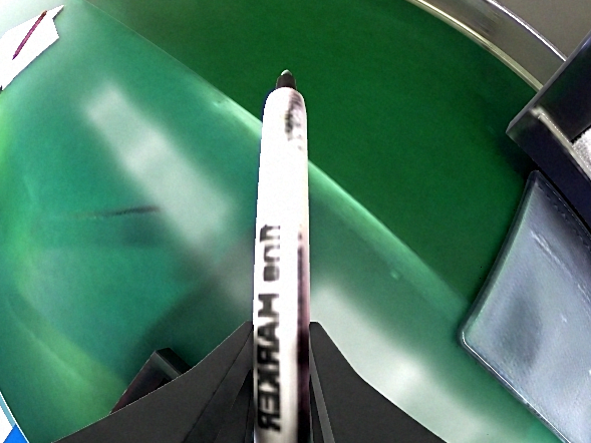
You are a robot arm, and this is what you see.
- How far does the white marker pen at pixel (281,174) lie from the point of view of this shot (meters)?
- ~0.087 m.
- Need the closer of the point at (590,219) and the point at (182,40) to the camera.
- The point at (590,219).
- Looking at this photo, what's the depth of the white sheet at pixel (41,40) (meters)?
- ~0.265 m.
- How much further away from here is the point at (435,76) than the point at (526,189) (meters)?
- ~0.042 m.
